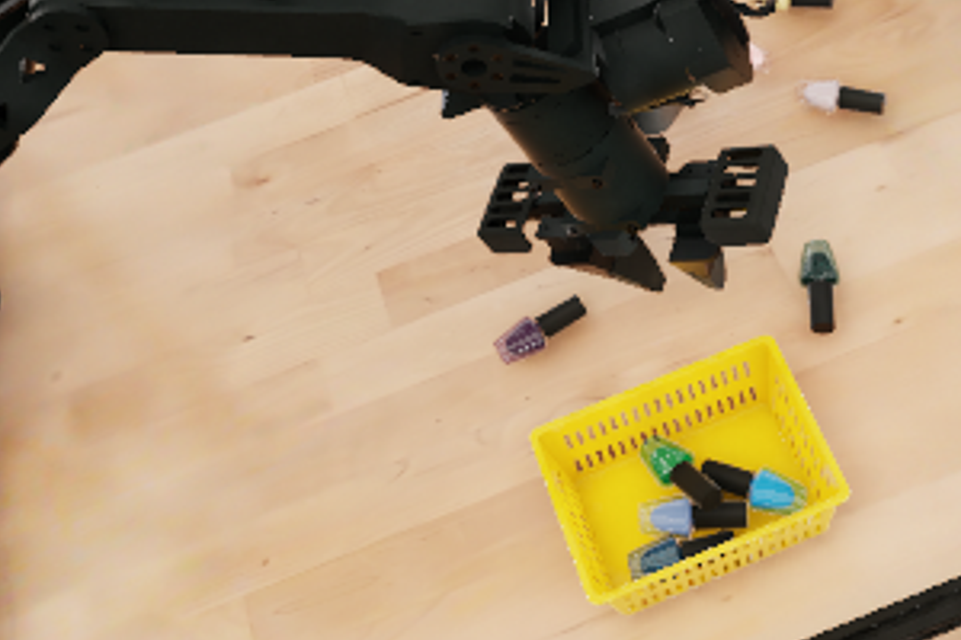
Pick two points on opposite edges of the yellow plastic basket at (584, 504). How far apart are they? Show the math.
True size ~ 15.1 cm
Edge pixels: (564, 529), (816, 424)
Size in the image = sqrt((816 - 564)**2 + (529 - 424)**2) = 273 px
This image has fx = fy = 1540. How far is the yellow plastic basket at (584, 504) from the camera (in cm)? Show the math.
Distance = focal length * true size / size in the image = 1540 * 15.1 / 273 = 85.2 cm
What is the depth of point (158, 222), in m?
1.100
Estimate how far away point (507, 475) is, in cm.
93.3
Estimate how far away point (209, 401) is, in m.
1.000
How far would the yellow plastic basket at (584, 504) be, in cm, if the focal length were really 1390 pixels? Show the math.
Distance = focal length * true size / size in the image = 1390 * 15.1 / 273 = 76.9 cm
